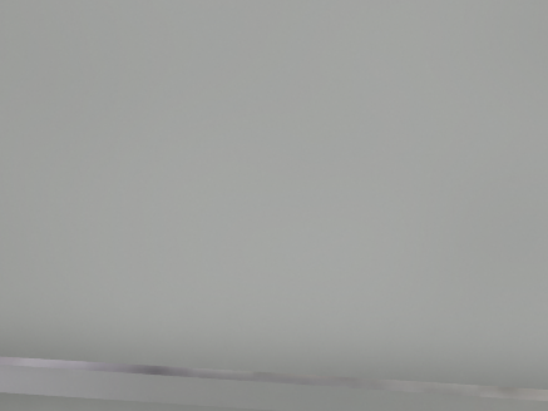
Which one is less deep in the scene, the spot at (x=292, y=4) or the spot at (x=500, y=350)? The spot at (x=292, y=4).
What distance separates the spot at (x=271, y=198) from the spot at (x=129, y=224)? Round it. 9 cm.
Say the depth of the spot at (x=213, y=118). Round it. 81 cm.
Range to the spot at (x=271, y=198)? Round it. 85 cm.
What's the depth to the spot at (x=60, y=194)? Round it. 85 cm.
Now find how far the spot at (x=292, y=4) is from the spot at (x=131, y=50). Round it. 9 cm.
